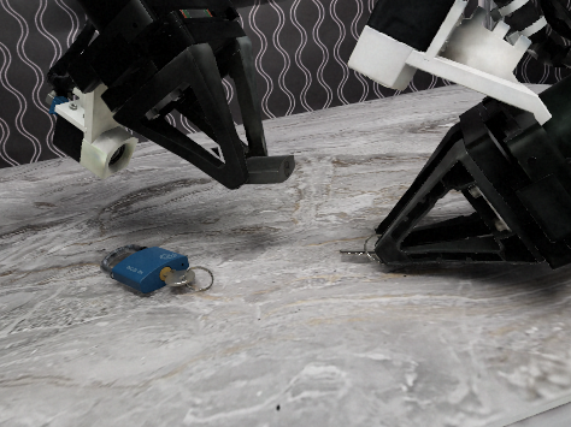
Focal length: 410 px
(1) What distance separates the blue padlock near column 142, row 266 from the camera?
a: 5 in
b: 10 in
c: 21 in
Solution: b
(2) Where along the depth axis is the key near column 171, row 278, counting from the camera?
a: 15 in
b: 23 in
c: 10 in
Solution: c
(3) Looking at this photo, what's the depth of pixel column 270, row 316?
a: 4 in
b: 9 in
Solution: b
